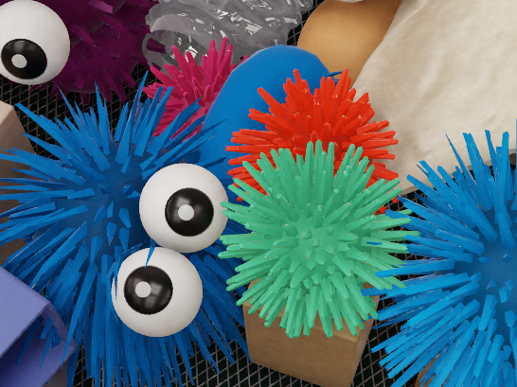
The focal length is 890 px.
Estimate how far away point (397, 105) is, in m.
0.223
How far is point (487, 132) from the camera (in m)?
0.204
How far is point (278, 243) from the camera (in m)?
0.182
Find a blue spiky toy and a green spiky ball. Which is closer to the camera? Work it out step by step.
Blue spiky toy: at (92, 207), depth ≈ 21.1 cm
Green spiky ball: at (307, 220), depth ≈ 19.0 cm
Depths: 19.0 < 21.1
Closer: green spiky ball
